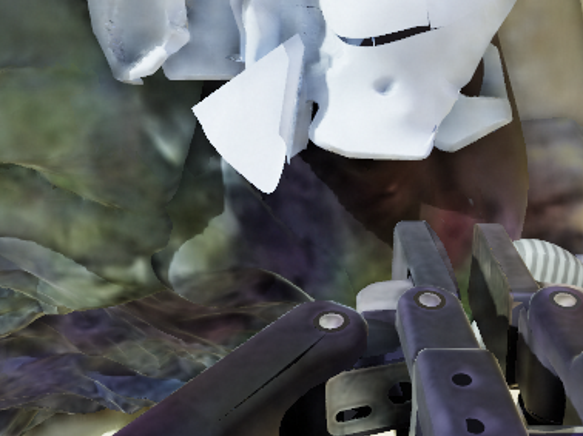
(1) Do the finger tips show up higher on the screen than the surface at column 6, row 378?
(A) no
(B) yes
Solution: B
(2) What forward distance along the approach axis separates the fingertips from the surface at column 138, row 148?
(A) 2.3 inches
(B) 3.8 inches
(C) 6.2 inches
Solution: C
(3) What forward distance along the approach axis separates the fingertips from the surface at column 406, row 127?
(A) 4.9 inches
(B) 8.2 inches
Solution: A
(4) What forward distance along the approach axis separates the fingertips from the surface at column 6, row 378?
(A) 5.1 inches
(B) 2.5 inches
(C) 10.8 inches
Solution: C
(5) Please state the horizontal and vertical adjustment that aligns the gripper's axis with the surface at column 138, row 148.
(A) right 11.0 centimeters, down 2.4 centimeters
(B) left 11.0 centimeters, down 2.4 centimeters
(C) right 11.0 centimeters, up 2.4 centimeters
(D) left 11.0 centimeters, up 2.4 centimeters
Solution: B
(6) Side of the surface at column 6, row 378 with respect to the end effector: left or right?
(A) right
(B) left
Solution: B
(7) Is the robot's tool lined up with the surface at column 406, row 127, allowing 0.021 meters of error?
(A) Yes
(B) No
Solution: A
